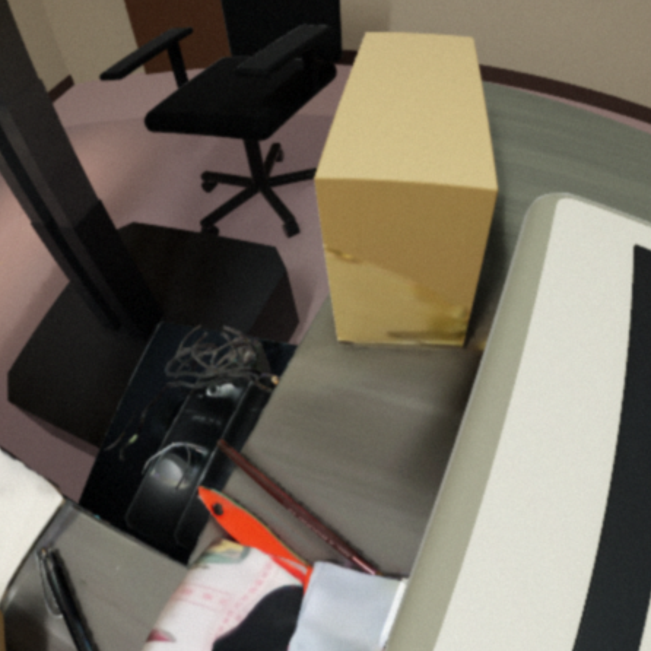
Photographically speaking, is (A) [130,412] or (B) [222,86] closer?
(A) [130,412]

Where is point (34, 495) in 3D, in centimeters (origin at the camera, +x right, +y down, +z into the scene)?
(-25.9, 13.1, 35.2)

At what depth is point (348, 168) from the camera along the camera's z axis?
27.2cm

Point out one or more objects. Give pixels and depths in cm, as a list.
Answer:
- brown carton (413, 189): 26.3 cm
- office chair (240, 98): 127.2 cm

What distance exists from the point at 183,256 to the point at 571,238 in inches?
43.99

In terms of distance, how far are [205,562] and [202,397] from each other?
270 mm

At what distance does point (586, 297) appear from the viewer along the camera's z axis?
0.20 metres

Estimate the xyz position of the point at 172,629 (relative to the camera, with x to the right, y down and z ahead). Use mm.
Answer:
(-112, 198, 273)

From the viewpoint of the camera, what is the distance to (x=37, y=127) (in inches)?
25.46

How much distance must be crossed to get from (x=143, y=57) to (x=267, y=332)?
895 millimetres

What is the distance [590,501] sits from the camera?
14.3 cm

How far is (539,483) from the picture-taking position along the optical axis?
0.15 m

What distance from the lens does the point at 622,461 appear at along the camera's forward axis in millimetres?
148

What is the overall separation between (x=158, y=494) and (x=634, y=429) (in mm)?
471

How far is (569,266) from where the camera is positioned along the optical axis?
20.8cm

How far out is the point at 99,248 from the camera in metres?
0.86

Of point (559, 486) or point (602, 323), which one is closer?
point (559, 486)

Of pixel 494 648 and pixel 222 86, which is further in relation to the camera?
pixel 222 86
